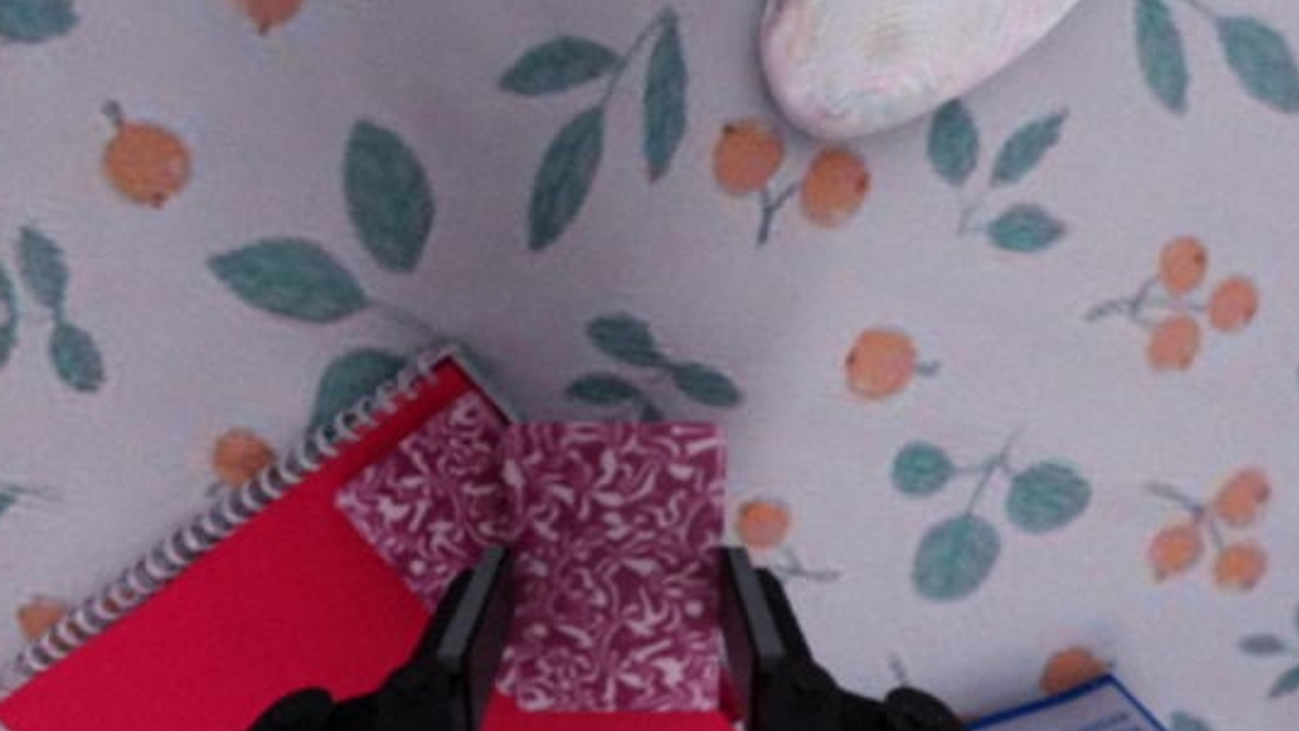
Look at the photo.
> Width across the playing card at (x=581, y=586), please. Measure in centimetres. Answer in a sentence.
It's about 5.5 cm across.
